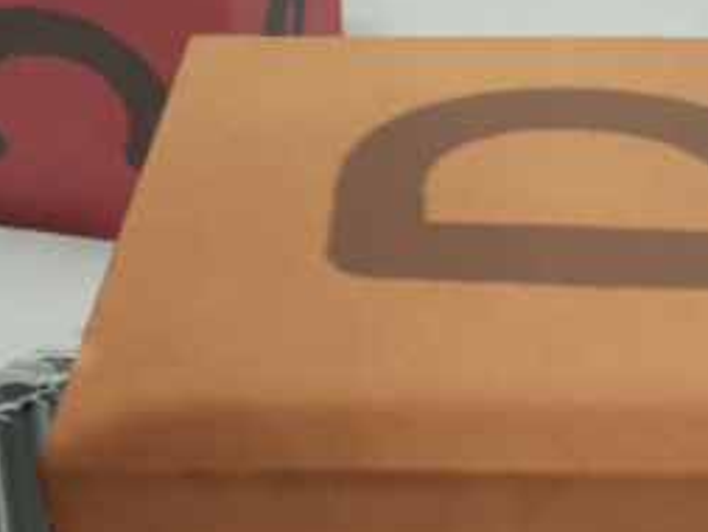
> I need to know if the spot at pixel (155, 281) is closer than 6 centimeters to the camera. Answer yes or no.
No.
> What's the z-distance of the spot at pixel (625, 219) from the camera?
9.6 centimeters.
> Would you say the spot at pixel (250, 399) or the spot at pixel (20, 301) is farther from the camera?
The spot at pixel (20, 301).
> Estimate how far from the lens the spot at pixel (281, 180) is.
10.2 centimeters.
> What's the distance to the spot at pixel (561, 298) from the camera position?
9.0 centimeters.
> Distance, the spot at pixel (625, 219) to the spot at pixel (155, 281)?
2.8 centimeters.
> Has the spot at pixel (555, 163) got more than 5 centimeters of space between it and the camera? Answer yes or no.
Yes.
> Based on this photo, what's the distance between the spot at pixel (561, 298) and the spot at pixel (250, 399)?
1.9 centimeters.
